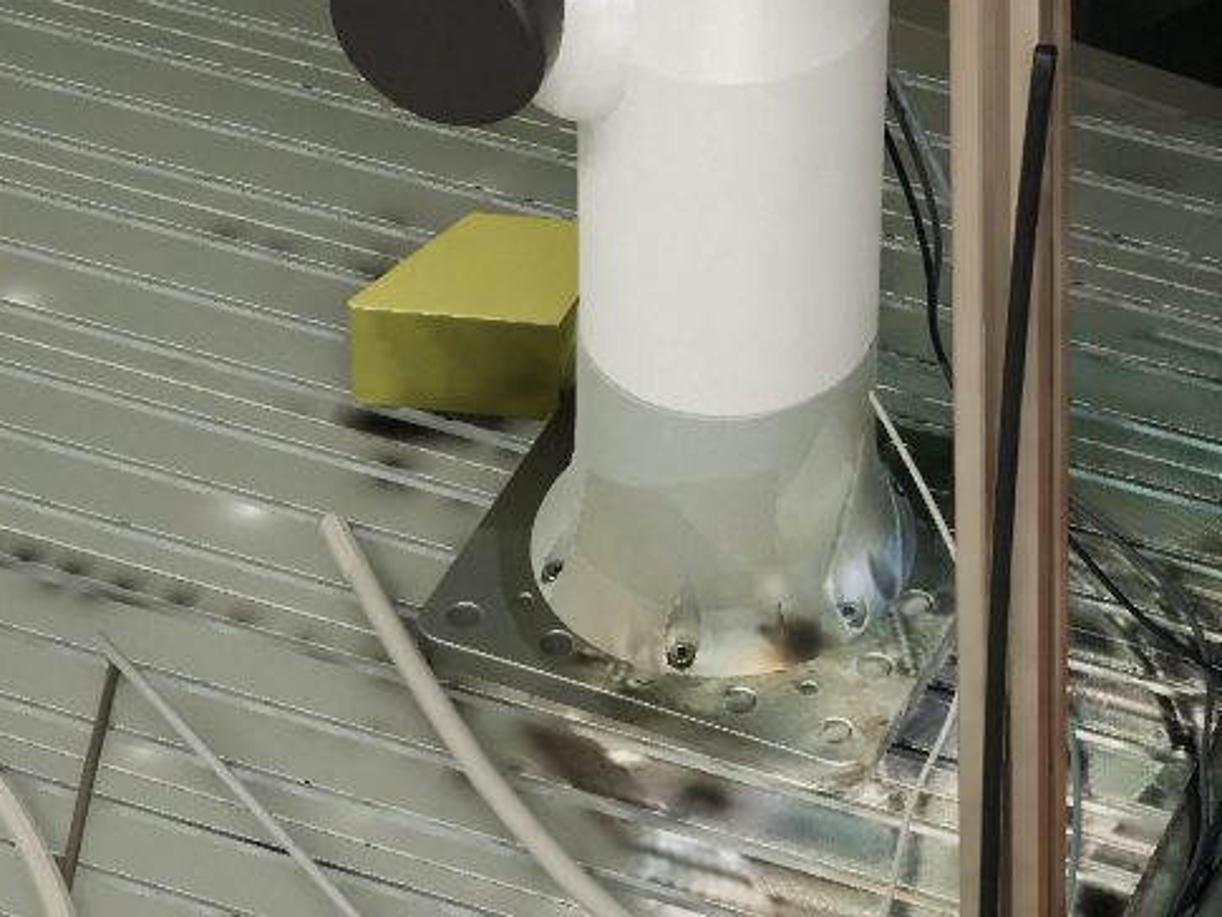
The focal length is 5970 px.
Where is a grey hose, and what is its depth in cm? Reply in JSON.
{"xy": [565, 867], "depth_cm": 252.5}
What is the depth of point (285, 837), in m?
2.54
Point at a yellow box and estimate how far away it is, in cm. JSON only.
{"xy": [414, 346], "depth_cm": 275.8}
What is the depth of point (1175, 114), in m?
3.94
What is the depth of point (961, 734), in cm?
203.0
